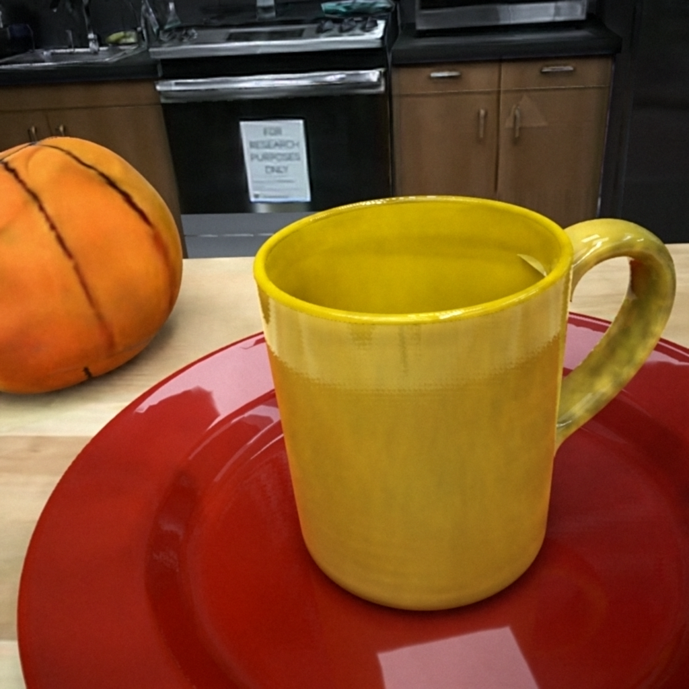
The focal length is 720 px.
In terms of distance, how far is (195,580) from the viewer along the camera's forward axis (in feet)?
0.770

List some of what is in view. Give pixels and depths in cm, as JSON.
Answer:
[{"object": "yellow mug", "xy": [368, 301], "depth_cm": 24.6}]

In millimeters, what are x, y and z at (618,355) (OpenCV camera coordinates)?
(88, 4, 230)

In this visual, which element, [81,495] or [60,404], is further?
[60,404]

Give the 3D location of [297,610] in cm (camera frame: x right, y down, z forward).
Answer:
(-1.5, 8.2, 22.0)

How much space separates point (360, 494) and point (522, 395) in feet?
0.165

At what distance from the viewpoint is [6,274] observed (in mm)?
309

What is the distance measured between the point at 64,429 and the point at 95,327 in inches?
1.90

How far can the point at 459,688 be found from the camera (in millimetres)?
194

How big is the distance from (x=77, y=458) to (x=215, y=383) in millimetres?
67

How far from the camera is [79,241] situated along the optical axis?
1.046ft

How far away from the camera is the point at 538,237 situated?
0.209 m

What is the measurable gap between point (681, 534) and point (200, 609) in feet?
0.515

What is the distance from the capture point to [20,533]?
0.877ft

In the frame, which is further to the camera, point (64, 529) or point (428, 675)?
point (64, 529)

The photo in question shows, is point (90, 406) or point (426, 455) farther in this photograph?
point (90, 406)

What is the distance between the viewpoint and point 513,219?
0.714 feet

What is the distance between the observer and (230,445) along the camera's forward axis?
0.288 m
